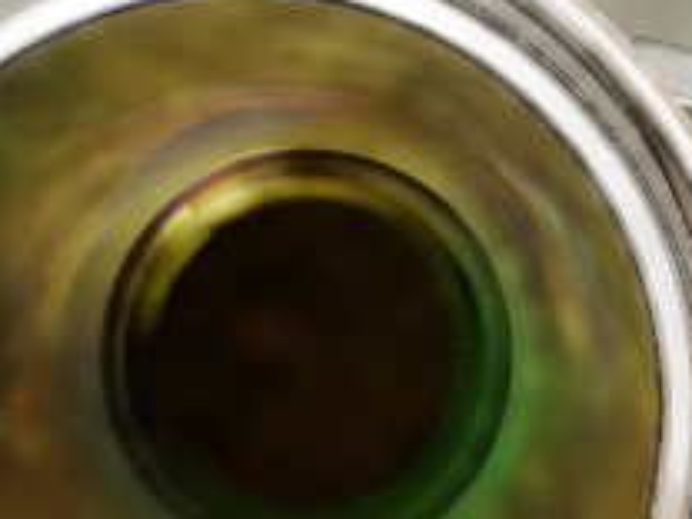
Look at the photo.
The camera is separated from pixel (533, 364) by 10.0in.
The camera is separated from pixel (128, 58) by 6.7in.
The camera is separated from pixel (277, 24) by 6.6in.
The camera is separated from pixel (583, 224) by 6.5in.
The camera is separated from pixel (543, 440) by 9.0in.
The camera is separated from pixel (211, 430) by 11.8in.
